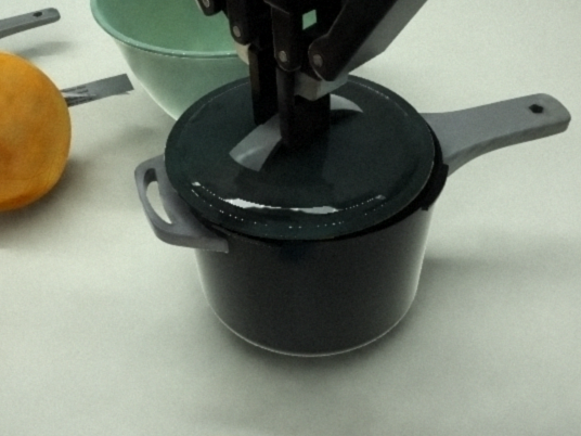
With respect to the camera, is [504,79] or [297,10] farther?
[504,79]

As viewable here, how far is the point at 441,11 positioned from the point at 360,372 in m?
0.33

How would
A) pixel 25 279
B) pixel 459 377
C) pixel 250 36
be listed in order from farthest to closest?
1. pixel 25 279
2. pixel 459 377
3. pixel 250 36

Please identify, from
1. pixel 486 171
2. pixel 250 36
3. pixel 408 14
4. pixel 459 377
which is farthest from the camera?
pixel 486 171

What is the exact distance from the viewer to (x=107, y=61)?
21.77 inches

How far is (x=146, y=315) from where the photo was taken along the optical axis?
0.37m

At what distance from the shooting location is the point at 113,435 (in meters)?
0.32

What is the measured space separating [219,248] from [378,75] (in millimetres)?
260

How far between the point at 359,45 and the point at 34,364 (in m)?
0.22

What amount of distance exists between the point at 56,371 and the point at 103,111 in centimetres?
21.3

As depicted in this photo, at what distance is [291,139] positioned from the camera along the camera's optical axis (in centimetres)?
29.4

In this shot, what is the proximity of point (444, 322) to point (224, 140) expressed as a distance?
0.450 feet

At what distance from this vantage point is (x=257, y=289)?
12.17 inches

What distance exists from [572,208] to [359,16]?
0.23 m

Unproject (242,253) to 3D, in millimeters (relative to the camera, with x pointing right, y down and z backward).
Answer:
(-19, 14, -296)

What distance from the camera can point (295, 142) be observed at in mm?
296

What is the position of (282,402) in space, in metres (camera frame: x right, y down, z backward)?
(-0.004, 0.081, -0.331)

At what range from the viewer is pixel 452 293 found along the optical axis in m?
0.37

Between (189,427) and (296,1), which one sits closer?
(296,1)

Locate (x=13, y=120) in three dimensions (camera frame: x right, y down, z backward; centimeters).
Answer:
(-14.6, -5.1, -39.3)

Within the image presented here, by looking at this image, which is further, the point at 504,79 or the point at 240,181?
the point at 504,79

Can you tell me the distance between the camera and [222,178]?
295mm

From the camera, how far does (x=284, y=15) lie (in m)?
0.25
